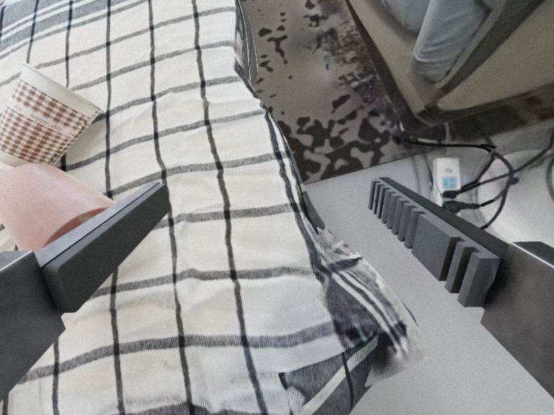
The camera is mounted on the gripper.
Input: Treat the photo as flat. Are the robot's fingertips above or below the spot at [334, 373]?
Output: above
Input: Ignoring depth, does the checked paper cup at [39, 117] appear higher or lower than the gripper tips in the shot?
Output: higher
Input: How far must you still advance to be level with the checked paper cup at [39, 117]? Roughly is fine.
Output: about 6 inches
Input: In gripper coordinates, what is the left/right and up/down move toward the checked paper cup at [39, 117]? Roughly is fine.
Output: 9 inches to the left, then 1 inch up
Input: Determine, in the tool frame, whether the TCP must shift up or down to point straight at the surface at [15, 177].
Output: down
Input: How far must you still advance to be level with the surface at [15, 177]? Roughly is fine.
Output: about 4 inches
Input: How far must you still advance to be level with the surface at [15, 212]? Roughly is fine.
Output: about 3 inches
